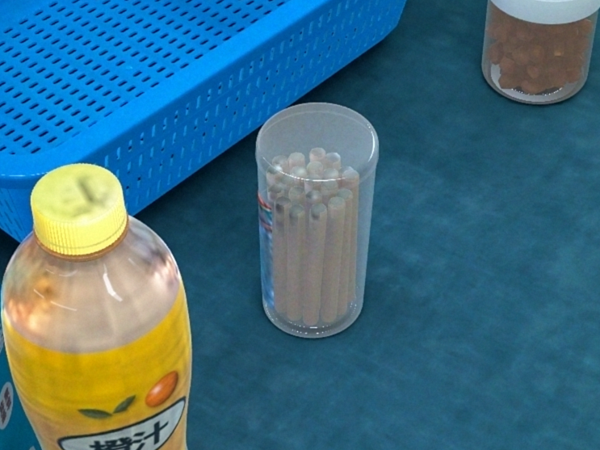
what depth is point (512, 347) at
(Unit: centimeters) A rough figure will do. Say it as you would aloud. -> seventy centimetres
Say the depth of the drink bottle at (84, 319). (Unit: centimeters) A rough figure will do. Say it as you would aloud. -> forty-seven centimetres
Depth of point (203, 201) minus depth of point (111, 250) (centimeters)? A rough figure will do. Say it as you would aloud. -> thirty-one centimetres
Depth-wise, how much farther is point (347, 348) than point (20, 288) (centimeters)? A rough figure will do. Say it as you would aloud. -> twenty-two centimetres
